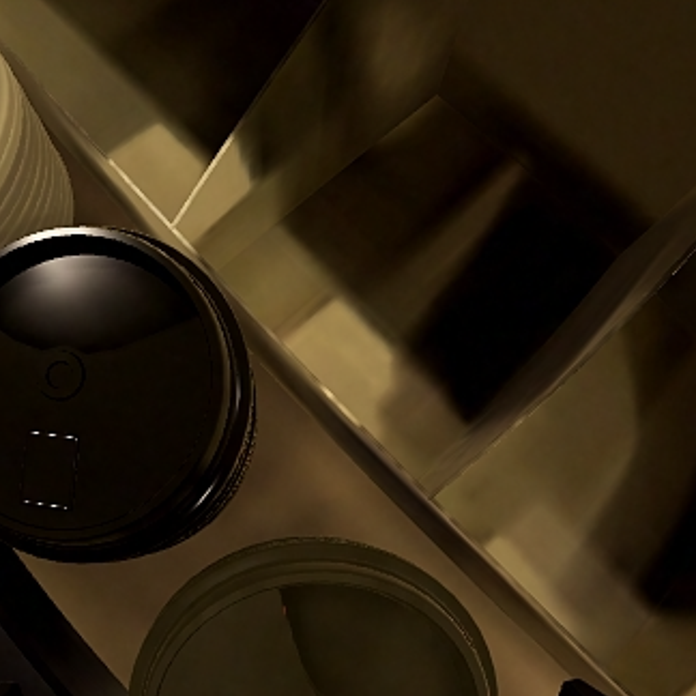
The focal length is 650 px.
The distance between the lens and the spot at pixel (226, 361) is 157 mm.
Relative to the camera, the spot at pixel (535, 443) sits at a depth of 220 mm.
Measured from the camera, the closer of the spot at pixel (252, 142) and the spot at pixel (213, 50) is the spot at pixel (252, 142).
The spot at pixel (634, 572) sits 211 mm from the camera.
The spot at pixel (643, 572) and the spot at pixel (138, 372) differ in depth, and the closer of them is the spot at pixel (138, 372).
